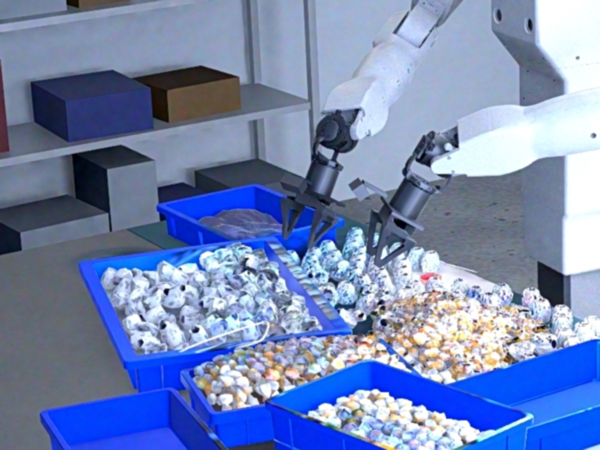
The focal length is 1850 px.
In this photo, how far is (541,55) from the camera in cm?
347.0

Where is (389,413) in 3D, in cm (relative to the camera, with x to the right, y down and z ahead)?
(13.5, 28.4, 279.1)

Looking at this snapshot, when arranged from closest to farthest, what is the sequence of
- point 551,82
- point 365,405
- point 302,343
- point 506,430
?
point 506,430
point 365,405
point 302,343
point 551,82

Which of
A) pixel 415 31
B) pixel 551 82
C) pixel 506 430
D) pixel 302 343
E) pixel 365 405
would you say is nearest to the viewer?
pixel 506 430

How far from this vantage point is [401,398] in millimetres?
2844

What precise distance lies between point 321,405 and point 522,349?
501 millimetres

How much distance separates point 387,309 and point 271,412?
0.675 meters

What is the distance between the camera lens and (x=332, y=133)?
136.10 inches

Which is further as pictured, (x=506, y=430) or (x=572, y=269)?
(x=572, y=269)

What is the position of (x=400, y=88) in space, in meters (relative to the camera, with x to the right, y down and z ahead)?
(0.198, -0.268, 3.649)

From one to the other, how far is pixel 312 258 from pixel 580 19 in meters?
0.709

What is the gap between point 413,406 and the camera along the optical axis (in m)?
2.804

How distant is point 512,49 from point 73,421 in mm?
1200

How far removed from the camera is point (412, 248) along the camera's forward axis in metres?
3.698

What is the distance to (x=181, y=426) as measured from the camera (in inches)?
115.57

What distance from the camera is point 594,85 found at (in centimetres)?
351.2

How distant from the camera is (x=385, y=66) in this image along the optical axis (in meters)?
3.632

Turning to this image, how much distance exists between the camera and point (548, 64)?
3.478 meters

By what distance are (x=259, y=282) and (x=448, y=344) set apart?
0.431 metres

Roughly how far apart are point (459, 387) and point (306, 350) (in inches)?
10.06

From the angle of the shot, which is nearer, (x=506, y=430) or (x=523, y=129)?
(x=506, y=430)

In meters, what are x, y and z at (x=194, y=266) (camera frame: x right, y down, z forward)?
(-0.205, 0.081, 3.583)
